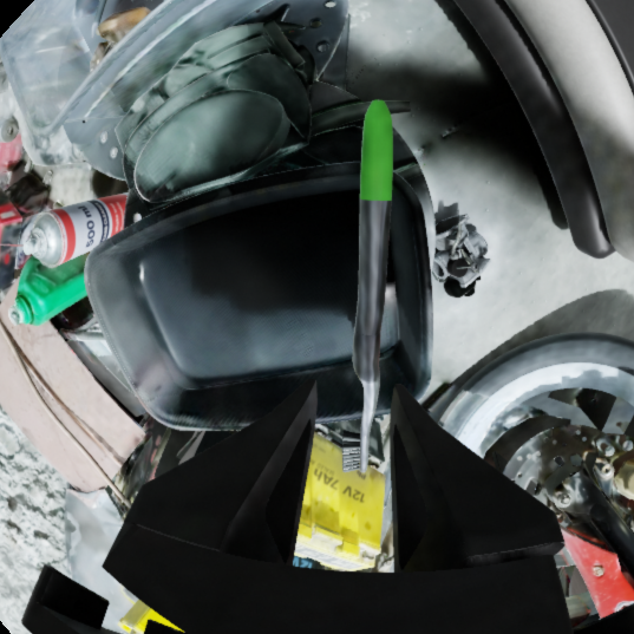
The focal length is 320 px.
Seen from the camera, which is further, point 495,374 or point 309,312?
point 495,374

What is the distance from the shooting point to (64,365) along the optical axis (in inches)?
14.83

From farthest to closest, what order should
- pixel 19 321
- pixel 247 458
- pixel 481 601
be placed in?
pixel 19 321 > pixel 247 458 > pixel 481 601

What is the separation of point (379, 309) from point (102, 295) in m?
0.15

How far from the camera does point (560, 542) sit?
0.03 metres

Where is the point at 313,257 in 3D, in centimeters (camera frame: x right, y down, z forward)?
(-0.2, -3.0, 15.7)

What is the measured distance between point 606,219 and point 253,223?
350mm

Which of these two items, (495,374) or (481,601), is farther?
(495,374)

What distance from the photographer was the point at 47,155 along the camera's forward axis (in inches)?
9.52

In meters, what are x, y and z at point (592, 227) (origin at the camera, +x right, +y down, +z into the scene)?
(0.313, -0.110, 0.258)

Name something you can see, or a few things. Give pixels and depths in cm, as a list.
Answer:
- toothbrush [368,291]: 11.6 cm

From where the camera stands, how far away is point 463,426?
1.430 feet

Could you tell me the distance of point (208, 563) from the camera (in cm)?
3.3

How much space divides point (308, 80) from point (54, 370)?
510 millimetres

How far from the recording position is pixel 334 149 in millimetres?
143

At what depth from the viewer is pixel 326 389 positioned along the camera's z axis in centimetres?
17.4

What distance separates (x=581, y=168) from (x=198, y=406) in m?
0.42

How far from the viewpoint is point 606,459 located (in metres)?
0.24
